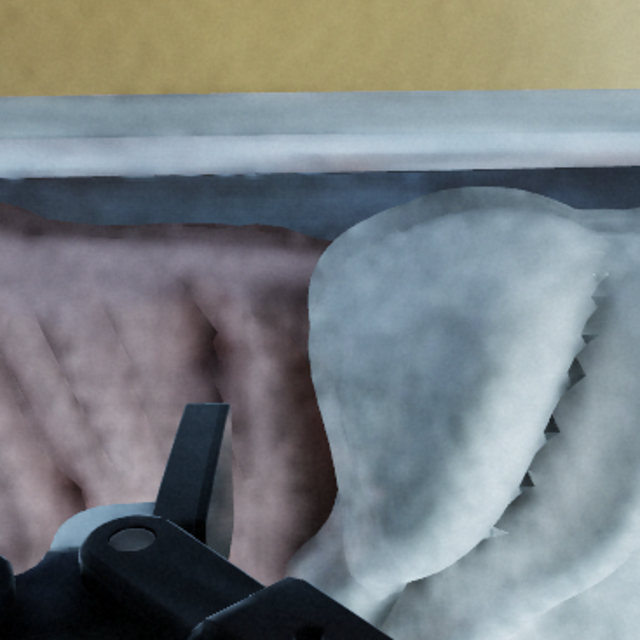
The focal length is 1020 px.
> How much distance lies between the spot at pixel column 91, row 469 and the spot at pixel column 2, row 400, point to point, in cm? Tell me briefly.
I'd say 2.8 cm.
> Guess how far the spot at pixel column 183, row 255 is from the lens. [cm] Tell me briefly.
21.7 cm, roughly.
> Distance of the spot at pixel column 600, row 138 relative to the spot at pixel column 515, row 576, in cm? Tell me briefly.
Around 7.2 cm.
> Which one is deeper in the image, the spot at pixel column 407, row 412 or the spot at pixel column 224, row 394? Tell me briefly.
It would be the spot at pixel column 224, row 394.
